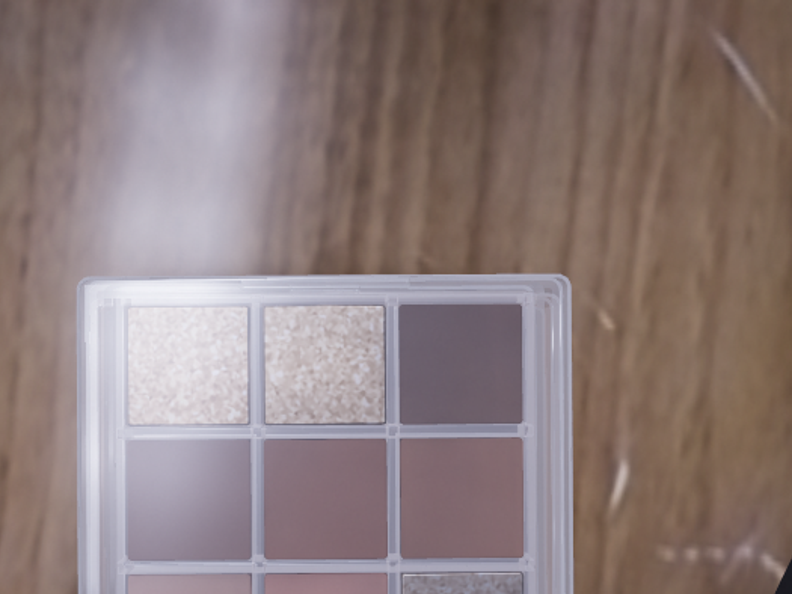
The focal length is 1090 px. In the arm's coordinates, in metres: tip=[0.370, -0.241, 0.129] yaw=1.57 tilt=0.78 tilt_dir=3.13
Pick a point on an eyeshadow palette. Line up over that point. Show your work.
Eyeshadow palette: at (383, 505)
Where the gripper would land: (351, 532)
Offset right in the image ≈ 0.005 m
Offset up in the image ≈ 0.004 m
Image right, in the arm's axes = (cos(yaw), sin(yaw)) = (cos(1.57), sin(1.57)) = (0.001, 1.000)
Image up, in the arm's axes = (-sin(yaw), cos(yaw)) = (-1.000, 0.001)
Move = offset right * image right + offset up * image up = 0.005 * (0.001, 1.000) + 0.004 * (-1.000, 0.001) = (-0.004, 0.005) m
Target = tip + move = (0.370, -0.241) + (-0.004, 0.005) = (0.366, -0.236) m
Distance to move = sqrt((-0.004)^2 + 0.005^2) = 0.006 m
Lined up to begin with (within 0.02 m)? 0.006 < 0.02, so yes
